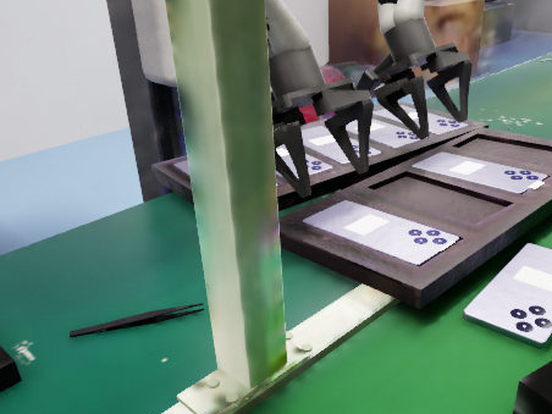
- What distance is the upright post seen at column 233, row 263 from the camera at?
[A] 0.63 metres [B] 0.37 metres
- [B] 0.37 metres
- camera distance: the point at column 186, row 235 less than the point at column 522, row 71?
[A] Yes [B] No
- [A] Yes
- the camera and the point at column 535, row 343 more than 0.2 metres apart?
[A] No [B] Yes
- [B] Yes
